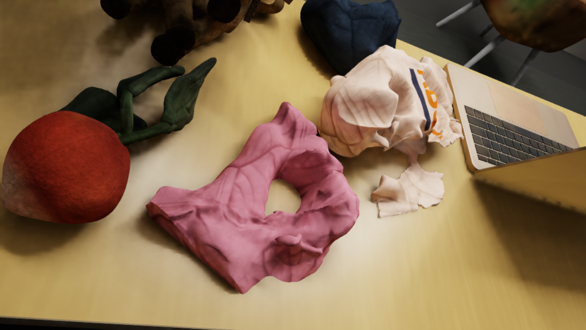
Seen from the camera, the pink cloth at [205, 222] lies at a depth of 0.31 m.
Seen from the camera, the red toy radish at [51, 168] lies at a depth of 0.24 m.
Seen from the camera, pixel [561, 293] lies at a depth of 0.51 m.
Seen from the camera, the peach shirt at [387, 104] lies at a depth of 0.38 m.
